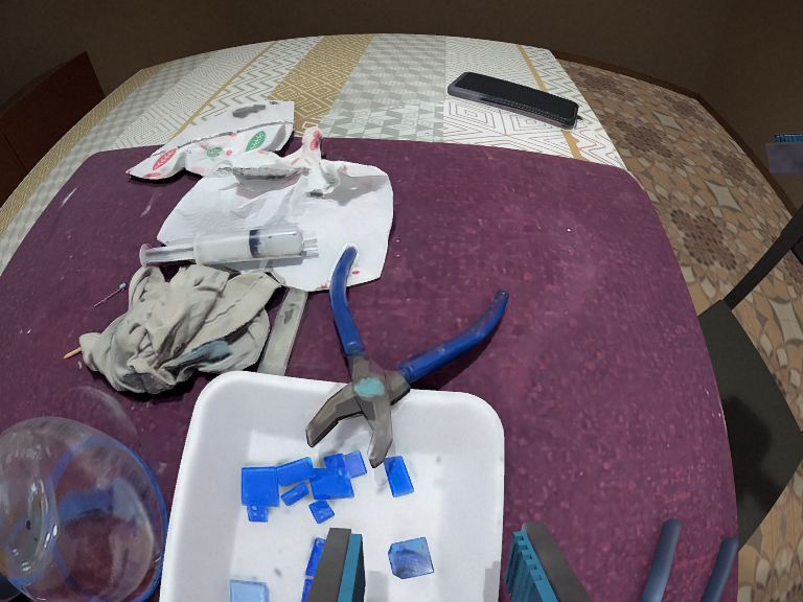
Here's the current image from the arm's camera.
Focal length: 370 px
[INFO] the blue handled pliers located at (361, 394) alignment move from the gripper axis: 0.029m left, then 0.024m up
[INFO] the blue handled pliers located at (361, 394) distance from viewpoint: 0.167m
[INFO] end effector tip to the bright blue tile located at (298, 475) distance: 0.100m
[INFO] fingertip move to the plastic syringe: 0.143m left, then 0.103m up, then 0.149m forward
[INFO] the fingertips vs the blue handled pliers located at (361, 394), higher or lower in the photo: Lower
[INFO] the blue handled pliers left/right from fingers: 0.029m left
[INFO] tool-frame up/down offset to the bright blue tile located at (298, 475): 0.018m down
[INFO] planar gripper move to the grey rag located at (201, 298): 0.133m left, then 0.066m up
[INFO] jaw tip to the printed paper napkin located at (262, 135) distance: 0.359m
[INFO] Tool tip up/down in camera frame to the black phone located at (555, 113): Up
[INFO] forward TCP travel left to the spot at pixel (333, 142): 0.266m
